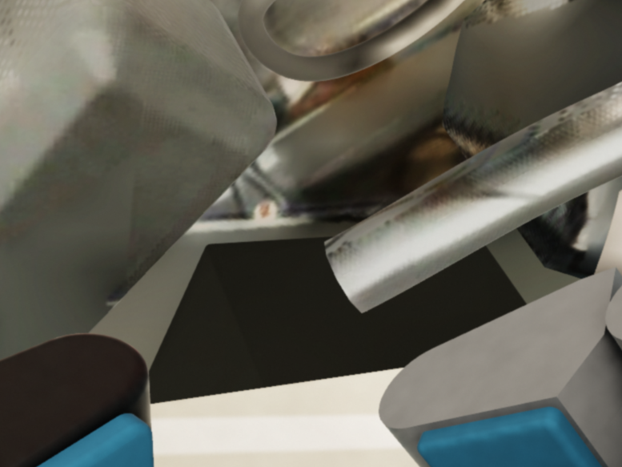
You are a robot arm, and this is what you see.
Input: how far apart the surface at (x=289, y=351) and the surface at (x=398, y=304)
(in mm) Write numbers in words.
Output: Fifty-four millimetres
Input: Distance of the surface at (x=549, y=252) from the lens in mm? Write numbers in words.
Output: Three hundred forty-three millimetres
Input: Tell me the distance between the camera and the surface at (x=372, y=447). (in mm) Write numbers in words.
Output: Two hundred sixty-seven millimetres
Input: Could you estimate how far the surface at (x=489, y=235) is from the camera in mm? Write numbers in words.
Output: Two hundred ninety-seven millimetres
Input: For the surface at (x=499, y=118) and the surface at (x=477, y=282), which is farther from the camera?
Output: The surface at (x=477, y=282)
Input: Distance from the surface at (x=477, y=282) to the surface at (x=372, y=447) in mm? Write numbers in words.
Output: One hundred sixty-seven millimetres
